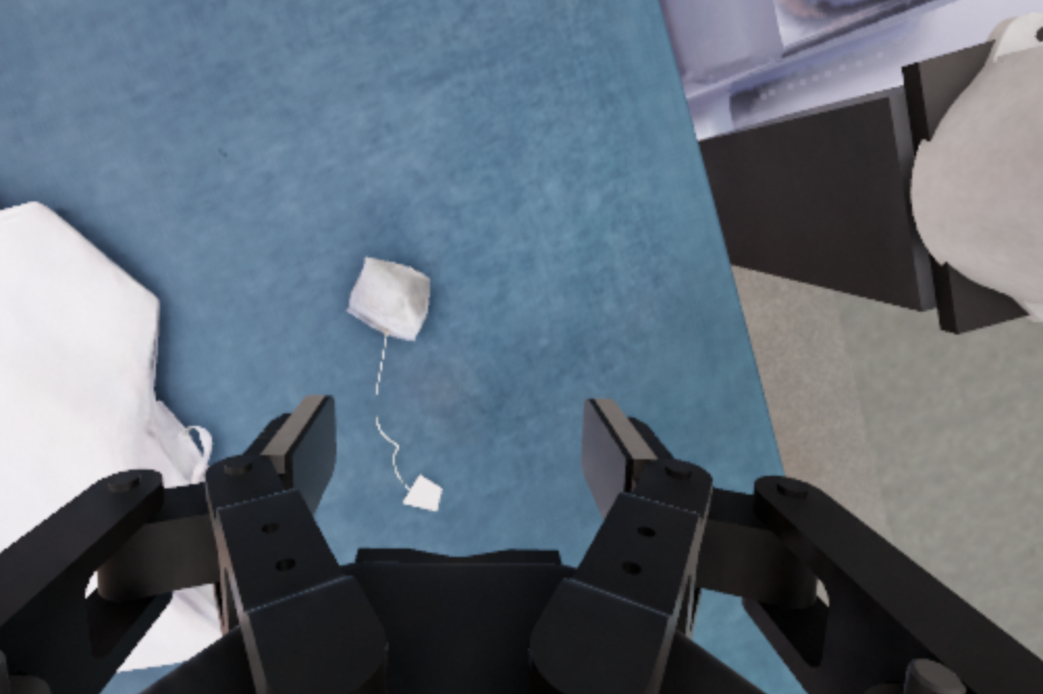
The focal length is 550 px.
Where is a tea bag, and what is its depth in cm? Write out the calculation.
Position in the image: (377, 298)
Opposite edges: (355, 286), (427, 310)
Span in pixels = sqrt((427 - 355)^2 + (310 - 286)^2) = 76 px
Real span ≈ 4.6 cm
Depth = focal length * real span / span in pixels = 550 * 4.6 / 76 = 33.3 cm
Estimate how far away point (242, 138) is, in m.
0.338
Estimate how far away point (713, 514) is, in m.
0.101
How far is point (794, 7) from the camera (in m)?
0.462
